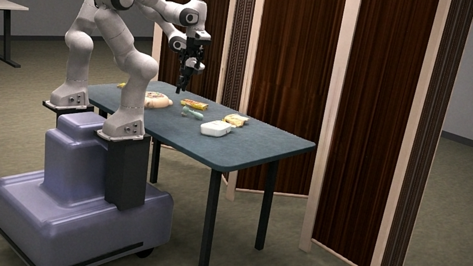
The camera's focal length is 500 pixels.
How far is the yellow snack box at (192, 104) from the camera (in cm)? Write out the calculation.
Physical span ~ 16.7 cm
Endpoints: (180, 101), (207, 108)
Span in the image = sqrt((207 - 180)**2 + (108 - 101)**2) = 28 px
Distance from the camera = focal length * physical span / span in the image = 500 * 16.7 / 28 = 298.2 cm
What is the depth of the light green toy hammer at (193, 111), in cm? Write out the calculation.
Physical span ~ 12.1 cm
Endpoints: (182, 108), (203, 115)
Span in the image = sqrt((203 - 182)**2 + (115 - 108)**2) = 22 px
Distance from the camera = focal length * physical span / span in the image = 500 * 12.1 / 22 = 275.0 cm
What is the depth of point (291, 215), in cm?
345.2
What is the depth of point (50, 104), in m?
2.592
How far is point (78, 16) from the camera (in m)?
2.550
